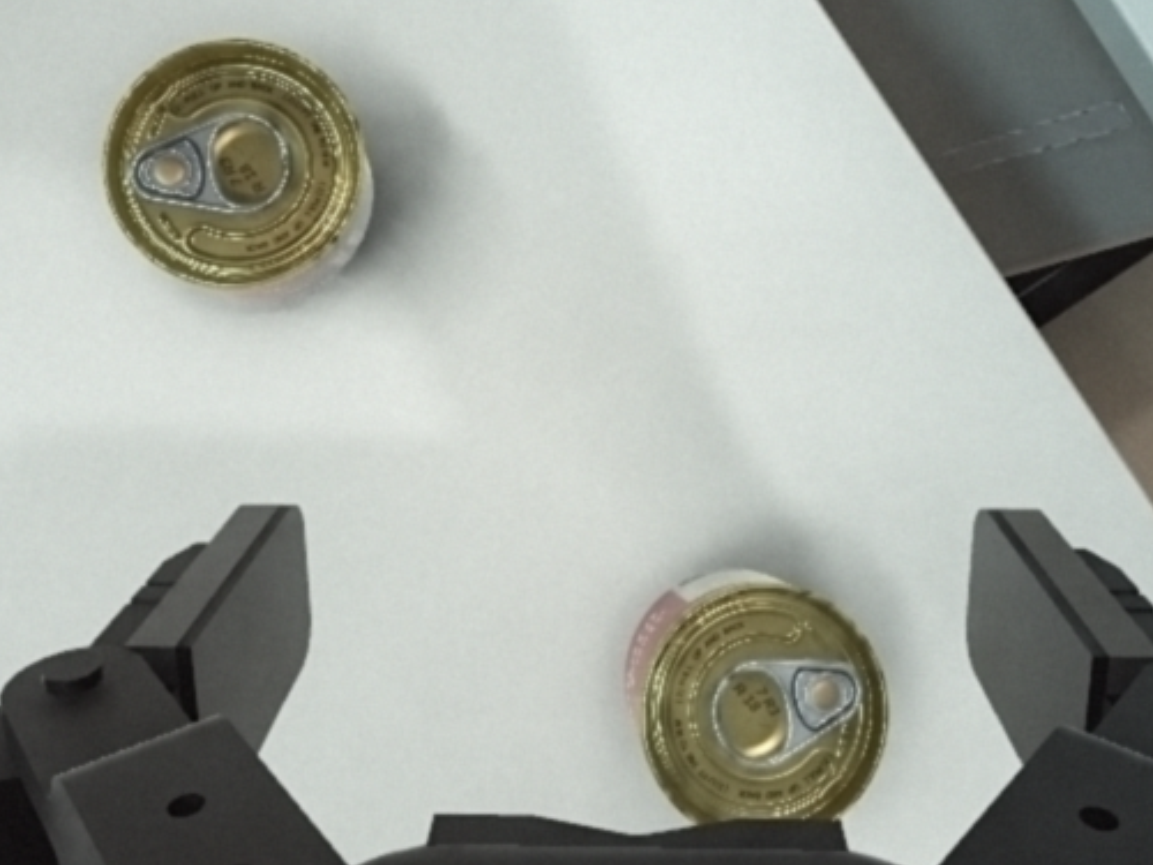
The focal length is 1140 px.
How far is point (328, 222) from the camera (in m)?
0.24
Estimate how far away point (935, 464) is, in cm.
28.5
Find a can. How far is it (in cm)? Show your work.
Position in the image: (264, 132)
Opposite edges: (110, 123), (371, 210)
Apparent span = sqrt((371 - 110)^2 + (210 - 123)^2) = 275 px
Actual span ≈ 5.6 cm
Depth = focal length * actual span / apparent span = 1140 * 5.6 / 275 = 23.2 cm
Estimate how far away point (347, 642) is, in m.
0.27
